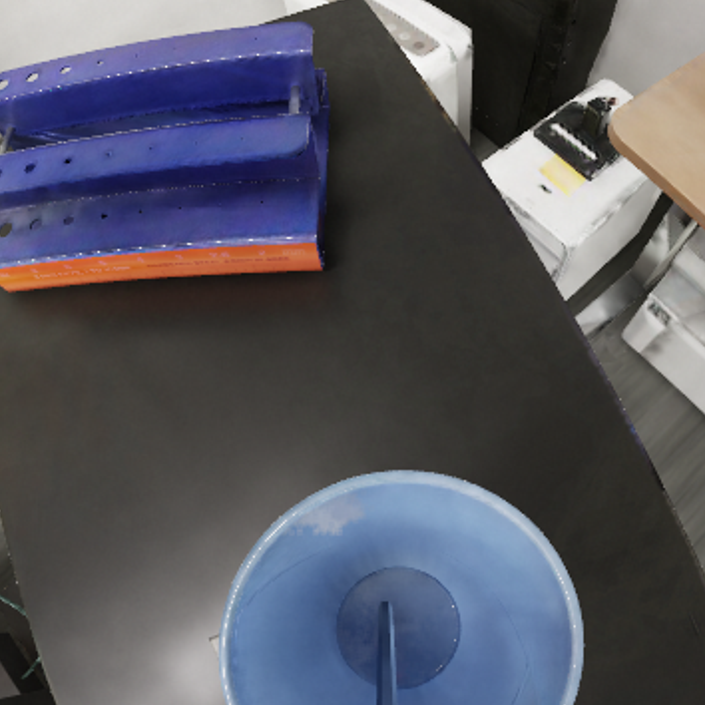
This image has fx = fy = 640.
Between the spot at (309, 10) and the spot at (78, 353), what's closest to the camera? Tell me briefly.
The spot at (78, 353) is nearer.

Tell me the distance from the viewpoint to the blue metal bracket at pixel (152, 202). Tell me briefly.
It's 32.1 cm away.

depth check: the spot at (588, 427) beyond the spot at (439, 218)? Answer yes or no.
No

Which object lies further away from the lens, the spot at (234, 614) or the spot at (122, 616)? Tell me briefly.
The more distant is the spot at (122, 616).

how far away is the spot at (345, 395) from the camera in this shot
Tell me briefly.
Roughly 31.0 cm.

What is the true 3D distance from the spot at (439, 218) to the blue metal bracket at pixel (152, 202)? Tell me briefly.
Approximately 15.3 cm.

Tell me the distance between the spot at (234, 614) and the spot at (122, 616). Tell me briefly.
It comes to 16.2 cm.

